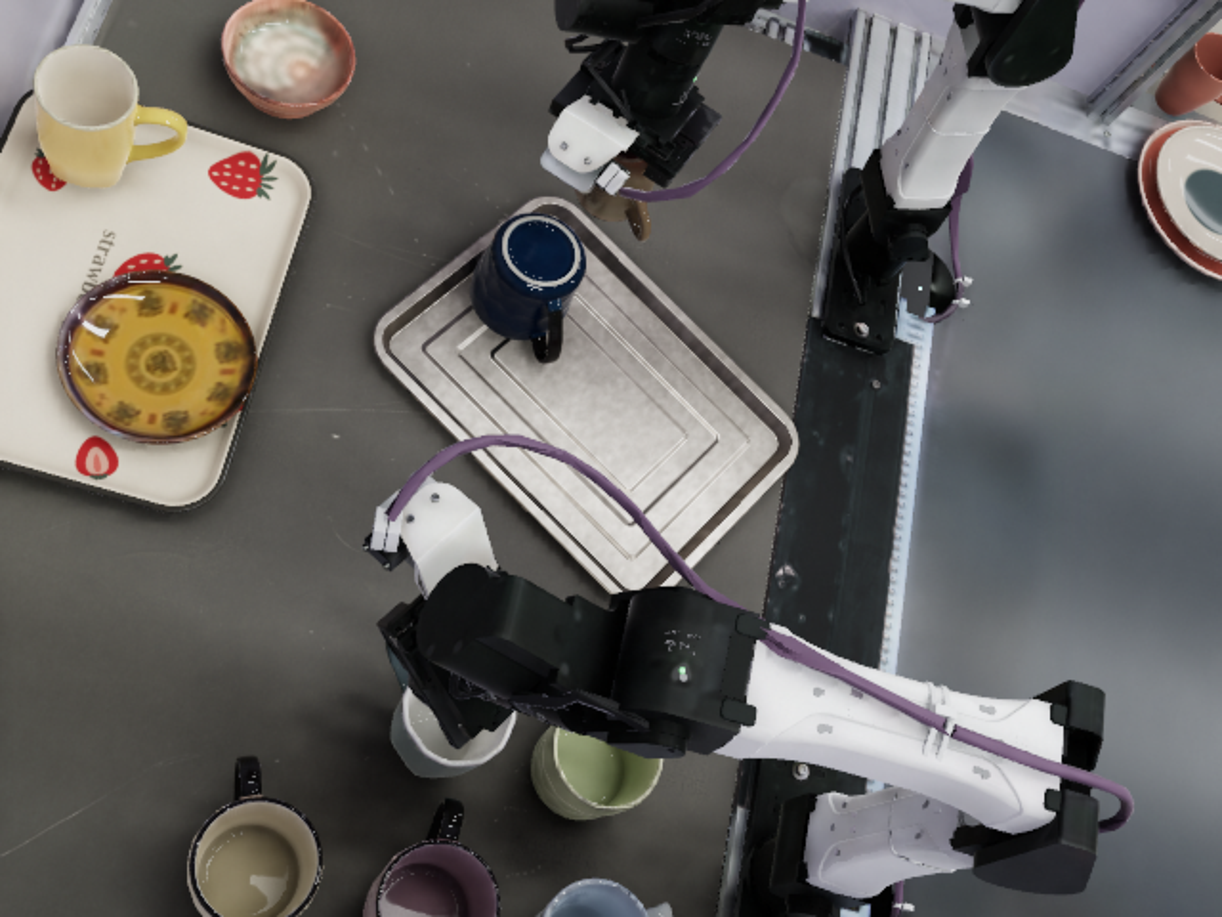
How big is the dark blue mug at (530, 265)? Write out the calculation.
Real size: about 11.5 cm
Opposite edges: (509, 337), (546, 214)
Apparent size = sqrt((546 - 509)^2 + (337 - 214)^2) = 128 px
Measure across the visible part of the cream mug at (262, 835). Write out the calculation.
Real size: about 8.4 cm
Opposite edges: (194, 835), (318, 835)
Apparent size = 318 - 194 = 124 px
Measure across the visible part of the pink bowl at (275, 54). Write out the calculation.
Real size: about 11.5 cm
Opposite edges: (223, 59), (354, 59)
Apparent size = 354 - 223 = 131 px
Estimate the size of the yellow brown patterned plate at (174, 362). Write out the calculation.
Real size: about 15.5 cm
Opposite edges: (89, 290), (223, 423)
Apparent size = sqrt((223 - 89)^2 + (423 - 290)^2) = 189 px
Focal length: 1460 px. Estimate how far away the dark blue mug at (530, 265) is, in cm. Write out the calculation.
Distance from the camera = focal length * real size / apparent size = 1460 * 11.5 / 128 = 131.2 cm
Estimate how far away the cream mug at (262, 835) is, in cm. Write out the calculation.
Distance from the camera = focal length * real size / apparent size = 1460 * 8.4 / 124 = 98.9 cm
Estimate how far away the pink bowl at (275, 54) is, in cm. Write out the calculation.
Distance from the camera = focal length * real size / apparent size = 1460 * 11.5 / 131 = 128.2 cm
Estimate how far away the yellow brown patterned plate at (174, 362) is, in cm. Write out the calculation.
Distance from the camera = focal length * real size / apparent size = 1460 * 15.5 / 189 = 119.7 cm
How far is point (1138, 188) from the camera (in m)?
1.591
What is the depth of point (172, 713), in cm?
110.7
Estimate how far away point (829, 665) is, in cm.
75.7
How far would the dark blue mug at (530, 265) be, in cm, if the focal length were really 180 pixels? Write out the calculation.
Distance from the camera = focal length * real size / apparent size = 180 * 11.5 / 128 = 16.2 cm
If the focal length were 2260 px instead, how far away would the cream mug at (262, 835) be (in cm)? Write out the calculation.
Distance from the camera = focal length * real size / apparent size = 2260 * 8.4 / 124 = 153.1 cm
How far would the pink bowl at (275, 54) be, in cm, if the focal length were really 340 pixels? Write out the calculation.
Distance from the camera = focal length * real size / apparent size = 340 * 11.5 / 131 = 29.8 cm
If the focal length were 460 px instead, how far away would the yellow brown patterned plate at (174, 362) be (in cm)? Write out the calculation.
Distance from the camera = focal length * real size / apparent size = 460 * 15.5 / 189 = 37.7 cm
